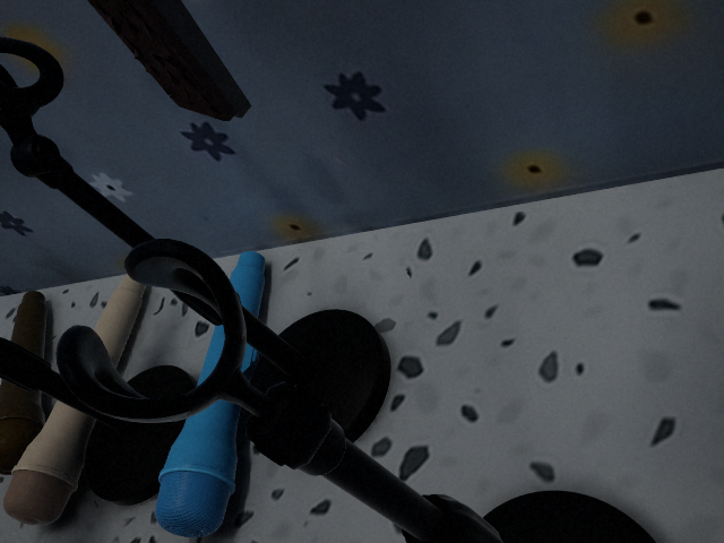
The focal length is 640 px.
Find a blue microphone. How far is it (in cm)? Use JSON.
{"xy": [182, 494], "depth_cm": 40.3}
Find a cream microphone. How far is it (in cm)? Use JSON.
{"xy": [40, 488], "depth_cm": 48.8}
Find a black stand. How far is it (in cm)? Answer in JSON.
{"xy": [556, 516], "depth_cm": 31.4}
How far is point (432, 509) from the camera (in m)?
0.197
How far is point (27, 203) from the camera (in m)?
0.611
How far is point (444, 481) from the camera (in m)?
0.372
